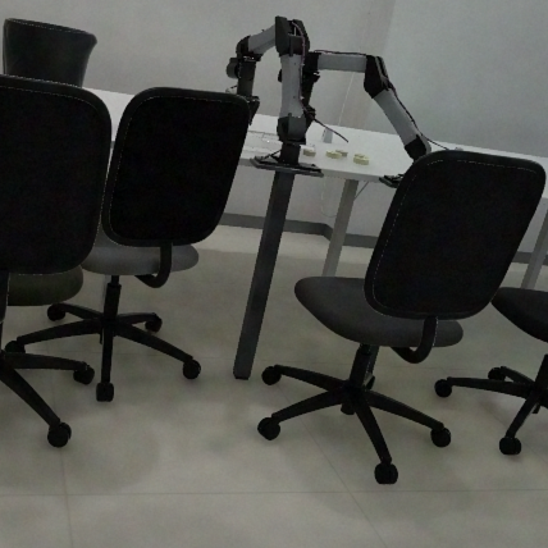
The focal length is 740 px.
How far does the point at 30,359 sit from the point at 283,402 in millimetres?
868

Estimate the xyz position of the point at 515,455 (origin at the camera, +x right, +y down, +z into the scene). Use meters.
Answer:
(0.798, 0.604, 2.534)

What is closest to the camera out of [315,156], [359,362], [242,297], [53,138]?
[53,138]

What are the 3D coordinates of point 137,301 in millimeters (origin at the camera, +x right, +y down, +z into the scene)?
(-579, 117, 3100)

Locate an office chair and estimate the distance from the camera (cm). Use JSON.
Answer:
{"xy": [7, 145], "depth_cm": 163.9}

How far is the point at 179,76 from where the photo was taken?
4105mm

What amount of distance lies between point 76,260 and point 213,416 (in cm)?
75.9

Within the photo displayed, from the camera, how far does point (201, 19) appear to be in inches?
158.90

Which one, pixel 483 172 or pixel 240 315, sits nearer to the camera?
pixel 483 172

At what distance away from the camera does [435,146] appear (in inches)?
151.27

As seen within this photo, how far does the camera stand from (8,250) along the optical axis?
1762 millimetres

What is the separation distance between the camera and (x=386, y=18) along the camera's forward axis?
14.017ft

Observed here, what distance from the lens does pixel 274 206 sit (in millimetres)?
2424

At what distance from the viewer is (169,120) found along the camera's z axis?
2.040 metres

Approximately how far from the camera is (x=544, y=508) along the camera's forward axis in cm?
227.3

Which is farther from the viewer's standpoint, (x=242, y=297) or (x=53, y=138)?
(x=242, y=297)

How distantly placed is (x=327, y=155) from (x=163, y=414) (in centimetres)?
117.2

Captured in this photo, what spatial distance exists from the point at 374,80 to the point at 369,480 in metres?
1.287
